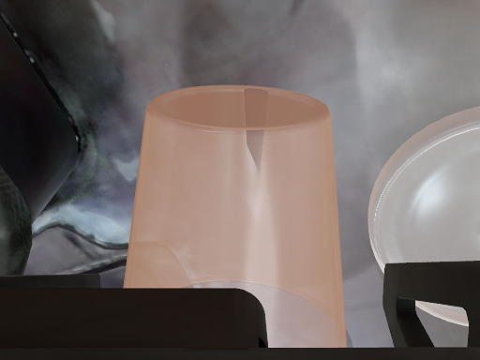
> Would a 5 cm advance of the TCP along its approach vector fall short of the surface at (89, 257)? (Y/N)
Y
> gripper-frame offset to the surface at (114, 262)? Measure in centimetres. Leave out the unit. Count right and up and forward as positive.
(-6.1, -2.5, 9.1)
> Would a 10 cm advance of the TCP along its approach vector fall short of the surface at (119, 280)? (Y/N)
N
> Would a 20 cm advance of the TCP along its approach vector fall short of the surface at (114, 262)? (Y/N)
N
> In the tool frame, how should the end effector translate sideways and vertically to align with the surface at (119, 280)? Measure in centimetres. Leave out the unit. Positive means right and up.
(-5.8, -3.3)
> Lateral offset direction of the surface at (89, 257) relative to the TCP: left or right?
left
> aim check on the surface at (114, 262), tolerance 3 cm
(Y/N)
N
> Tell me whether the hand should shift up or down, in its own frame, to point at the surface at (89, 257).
down
